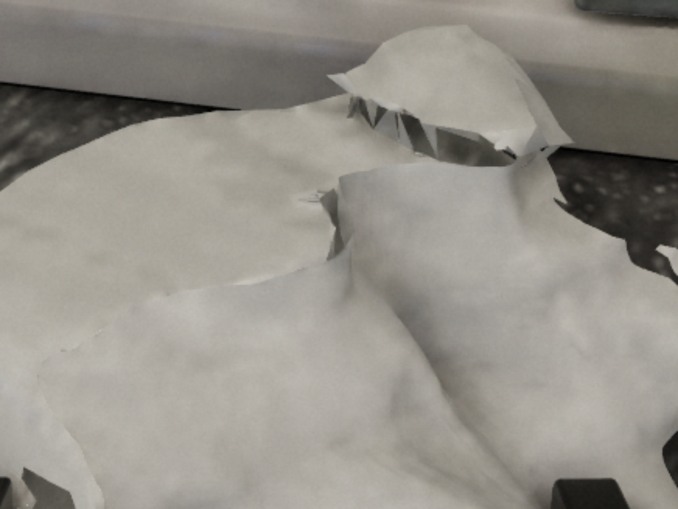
depth to the surface at [280, 16]: 0.232 metres
the surface at [489, 293] distance to camera: 0.171 metres
the surface at [380, 405] range from camera: 0.153 metres
Distance (the surface at [476, 164], the surface at [380, 405]): 0.052 metres
straight-line distance the surface at [251, 445] to the surface at [156, 66]: 0.108 metres
the surface at [156, 66] depth value: 0.239 metres
